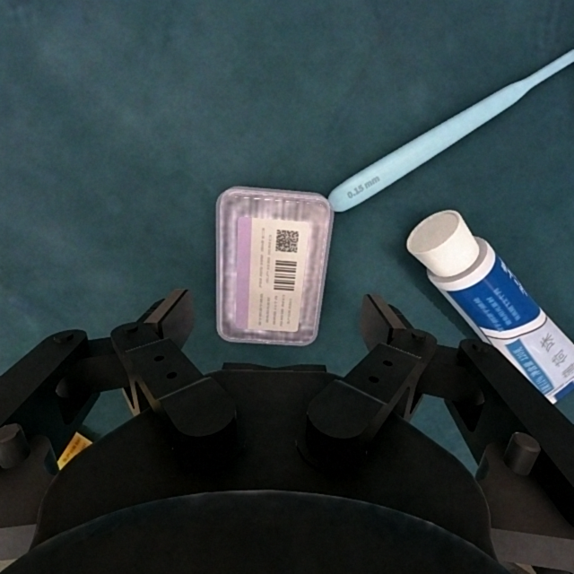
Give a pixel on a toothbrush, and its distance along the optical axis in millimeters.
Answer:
[427,151], 164 millimeters

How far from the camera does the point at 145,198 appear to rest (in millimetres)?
177

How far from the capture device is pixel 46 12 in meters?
0.14

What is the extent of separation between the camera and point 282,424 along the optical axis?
0.07 metres

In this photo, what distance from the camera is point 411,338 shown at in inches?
4.01

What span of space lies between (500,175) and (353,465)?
19.7 cm

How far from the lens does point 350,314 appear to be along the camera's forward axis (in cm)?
21.1

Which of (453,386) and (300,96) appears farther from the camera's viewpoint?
(300,96)

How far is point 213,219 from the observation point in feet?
0.60

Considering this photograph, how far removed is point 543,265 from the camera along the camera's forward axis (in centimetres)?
20.0

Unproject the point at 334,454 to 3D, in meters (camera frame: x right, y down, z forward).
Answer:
(0.009, 0.031, 0.055)

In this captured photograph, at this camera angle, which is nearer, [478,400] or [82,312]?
[478,400]

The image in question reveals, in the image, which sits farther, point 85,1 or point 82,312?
point 82,312

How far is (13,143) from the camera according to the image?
16.5 centimetres

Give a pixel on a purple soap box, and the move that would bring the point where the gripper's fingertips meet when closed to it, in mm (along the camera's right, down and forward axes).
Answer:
(280, 256), offset (1, -26, 13)

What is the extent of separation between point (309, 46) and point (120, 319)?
205mm

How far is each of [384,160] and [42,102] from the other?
189mm

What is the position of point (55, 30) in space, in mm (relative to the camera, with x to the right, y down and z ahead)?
(-116, -128, 146)
